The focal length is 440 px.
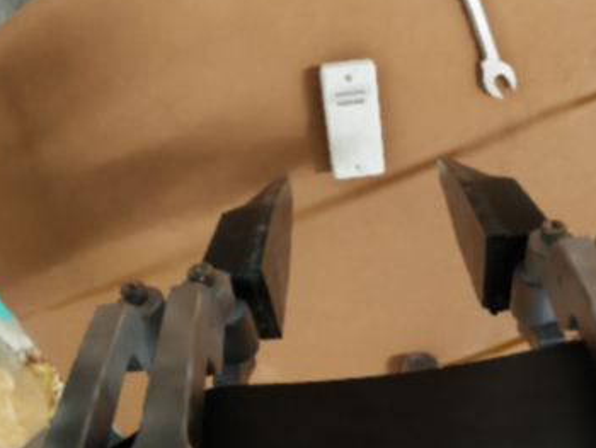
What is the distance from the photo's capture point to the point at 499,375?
51mm

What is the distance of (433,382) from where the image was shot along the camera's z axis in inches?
2.09

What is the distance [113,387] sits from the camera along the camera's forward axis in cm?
5.6

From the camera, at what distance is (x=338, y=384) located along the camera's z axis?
56mm

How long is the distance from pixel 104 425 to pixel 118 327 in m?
0.016

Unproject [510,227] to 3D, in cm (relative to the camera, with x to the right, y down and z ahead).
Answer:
(4.3, 0.2, 8.3)

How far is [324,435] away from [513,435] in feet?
0.072

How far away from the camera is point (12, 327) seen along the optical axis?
352 mm

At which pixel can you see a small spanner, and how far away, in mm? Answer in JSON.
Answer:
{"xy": [477, 16], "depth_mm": 156}

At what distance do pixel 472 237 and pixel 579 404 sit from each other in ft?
0.180

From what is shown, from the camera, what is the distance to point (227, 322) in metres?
0.081

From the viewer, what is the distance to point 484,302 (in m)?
0.089

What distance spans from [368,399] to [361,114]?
5.36 inches

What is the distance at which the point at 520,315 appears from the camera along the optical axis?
0.078 metres

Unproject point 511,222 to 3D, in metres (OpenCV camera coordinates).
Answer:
(0.044, 0.000, 0.084)

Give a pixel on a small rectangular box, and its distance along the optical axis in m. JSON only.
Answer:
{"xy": [358, 130], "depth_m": 0.175}
